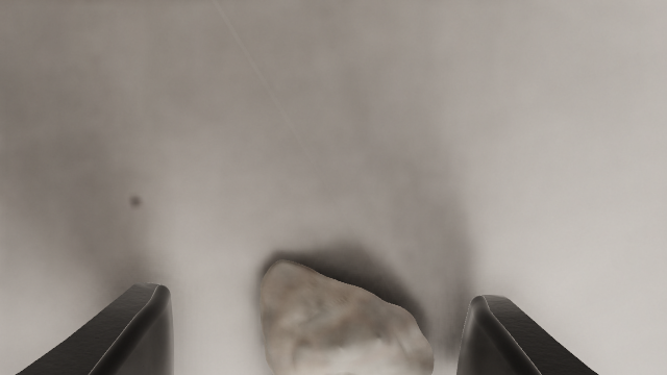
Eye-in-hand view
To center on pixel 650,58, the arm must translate right.
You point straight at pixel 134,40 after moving 3cm left and 5cm up.
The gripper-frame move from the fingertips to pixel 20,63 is 5cm left, 4cm up and 1cm forward.
